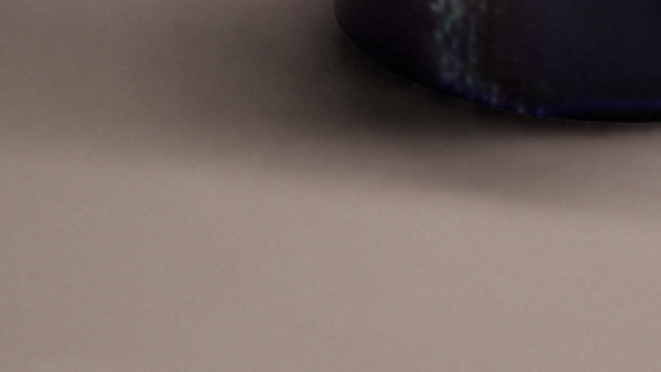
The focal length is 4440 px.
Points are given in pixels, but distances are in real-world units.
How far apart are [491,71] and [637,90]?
3.4 centimetres

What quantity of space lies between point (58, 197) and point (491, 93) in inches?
4.52

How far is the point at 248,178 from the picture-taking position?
3.270ft

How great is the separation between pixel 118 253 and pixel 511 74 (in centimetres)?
12.3

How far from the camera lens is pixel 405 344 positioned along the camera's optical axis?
925 mm

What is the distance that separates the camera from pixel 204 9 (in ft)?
3.564

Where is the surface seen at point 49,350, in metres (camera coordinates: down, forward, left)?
(0.034, 0.913, 0.058)

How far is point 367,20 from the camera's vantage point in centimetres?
105.7

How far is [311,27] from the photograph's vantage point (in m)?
1.080

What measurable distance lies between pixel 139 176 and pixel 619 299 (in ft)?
0.381

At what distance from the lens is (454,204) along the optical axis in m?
0.990

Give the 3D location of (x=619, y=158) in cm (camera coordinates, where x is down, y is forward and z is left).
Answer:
(-0.6, 101.9, -6.6)

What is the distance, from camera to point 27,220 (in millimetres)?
970

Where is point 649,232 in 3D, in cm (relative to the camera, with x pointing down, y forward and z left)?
(1.0, 98.3, -7.1)

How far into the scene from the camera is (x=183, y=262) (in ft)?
3.132

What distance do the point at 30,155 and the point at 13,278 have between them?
6.4cm

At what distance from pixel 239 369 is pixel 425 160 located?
0.117m

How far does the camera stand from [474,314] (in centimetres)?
94.0
